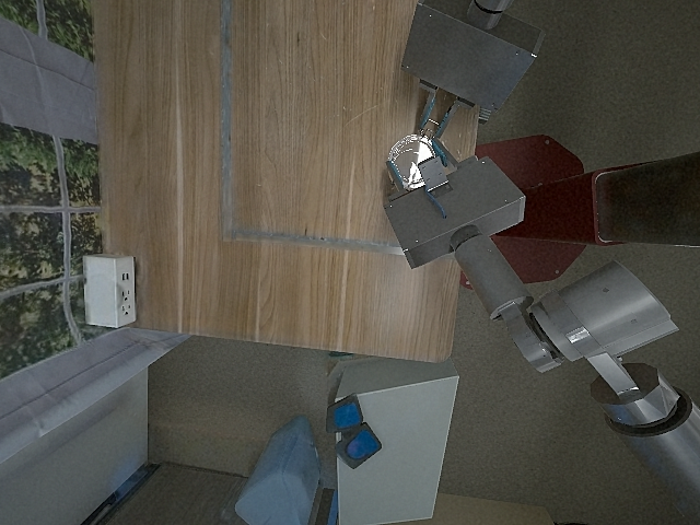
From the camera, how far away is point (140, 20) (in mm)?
572

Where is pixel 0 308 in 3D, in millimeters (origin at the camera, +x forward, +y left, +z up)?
(483, 544, -72)

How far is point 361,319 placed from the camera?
0.589 metres

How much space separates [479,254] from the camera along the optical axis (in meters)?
0.301

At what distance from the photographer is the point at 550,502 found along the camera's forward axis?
1.481 metres

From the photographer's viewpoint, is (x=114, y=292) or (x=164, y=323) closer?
(x=114, y=292)

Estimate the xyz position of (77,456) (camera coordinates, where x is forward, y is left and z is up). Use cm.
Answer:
(133.6, 118.4, -84.6)

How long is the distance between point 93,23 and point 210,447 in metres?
1.891

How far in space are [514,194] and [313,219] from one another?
0.358 m

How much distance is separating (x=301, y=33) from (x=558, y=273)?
1.079m

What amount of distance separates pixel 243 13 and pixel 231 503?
6.558 feet

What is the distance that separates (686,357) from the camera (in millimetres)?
1312

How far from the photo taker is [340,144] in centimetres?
55.2

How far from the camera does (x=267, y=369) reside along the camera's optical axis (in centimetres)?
159.3

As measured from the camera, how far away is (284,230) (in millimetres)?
586

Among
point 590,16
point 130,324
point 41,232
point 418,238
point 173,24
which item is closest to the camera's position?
point 418,238

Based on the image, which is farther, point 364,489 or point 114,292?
point 364,489
